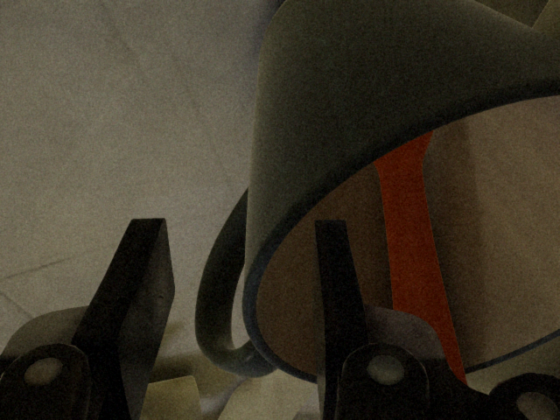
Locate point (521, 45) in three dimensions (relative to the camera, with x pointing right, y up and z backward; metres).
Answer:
(0.042, 0.028, -0.089)

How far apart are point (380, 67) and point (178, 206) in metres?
0.144

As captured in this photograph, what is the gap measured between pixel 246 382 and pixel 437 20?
0.292 metres

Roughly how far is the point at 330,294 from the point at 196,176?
135 millimetres

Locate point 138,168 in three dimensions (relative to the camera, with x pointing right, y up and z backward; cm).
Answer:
(-5.6, 1.6, -20.4)

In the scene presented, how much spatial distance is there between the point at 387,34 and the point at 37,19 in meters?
0.111

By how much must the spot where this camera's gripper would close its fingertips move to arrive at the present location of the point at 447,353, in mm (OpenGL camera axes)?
(54, -29, -23)

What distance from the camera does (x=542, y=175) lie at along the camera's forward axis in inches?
5.67

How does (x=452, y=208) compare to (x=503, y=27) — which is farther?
(x=452, y=208)

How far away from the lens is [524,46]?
0.291 feet

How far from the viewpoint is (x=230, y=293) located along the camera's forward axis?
0.569 ft

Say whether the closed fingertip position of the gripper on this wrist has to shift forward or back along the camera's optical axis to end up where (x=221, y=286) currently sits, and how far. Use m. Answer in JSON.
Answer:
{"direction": "forward", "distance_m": 0.054}

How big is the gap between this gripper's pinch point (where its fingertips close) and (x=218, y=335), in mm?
52

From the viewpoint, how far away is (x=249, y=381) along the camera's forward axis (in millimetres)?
343

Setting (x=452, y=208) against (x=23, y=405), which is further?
(x=452, y=208)

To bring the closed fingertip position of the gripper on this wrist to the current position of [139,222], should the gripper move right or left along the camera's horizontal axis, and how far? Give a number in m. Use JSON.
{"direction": "left", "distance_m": 0.020}

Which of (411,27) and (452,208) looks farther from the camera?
(452,208)

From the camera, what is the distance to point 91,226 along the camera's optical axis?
222mm

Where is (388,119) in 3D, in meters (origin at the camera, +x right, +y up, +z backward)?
(0.017, 0.014, -0.082)

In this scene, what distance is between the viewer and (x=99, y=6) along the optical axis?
6.19 inches

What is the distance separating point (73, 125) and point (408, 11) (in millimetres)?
127

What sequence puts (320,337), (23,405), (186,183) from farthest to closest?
(186,183) > (320,337) > (23,405)

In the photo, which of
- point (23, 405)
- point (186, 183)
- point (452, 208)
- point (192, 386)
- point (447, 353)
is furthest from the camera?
point (192, 386)

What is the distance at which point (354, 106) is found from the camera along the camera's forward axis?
3.57 inches

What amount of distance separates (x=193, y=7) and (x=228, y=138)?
0.054 meters

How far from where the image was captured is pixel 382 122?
0.270 ft

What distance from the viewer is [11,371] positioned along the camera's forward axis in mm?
70
